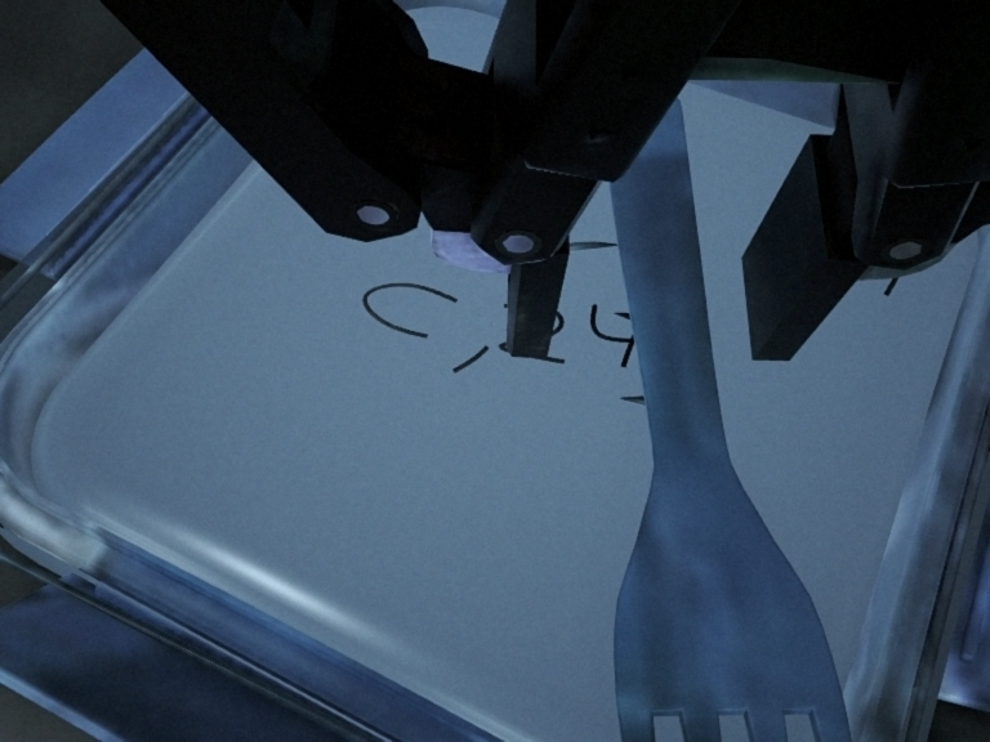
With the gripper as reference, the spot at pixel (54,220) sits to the left.
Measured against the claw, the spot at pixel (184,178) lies left.
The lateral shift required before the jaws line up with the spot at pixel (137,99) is 102 millimetres left.
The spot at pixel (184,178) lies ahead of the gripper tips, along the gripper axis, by 9 millimetres.
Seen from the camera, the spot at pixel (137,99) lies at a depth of 204 millimetres.
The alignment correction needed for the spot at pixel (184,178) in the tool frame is 88 millimetres left and 32 millimetres up.
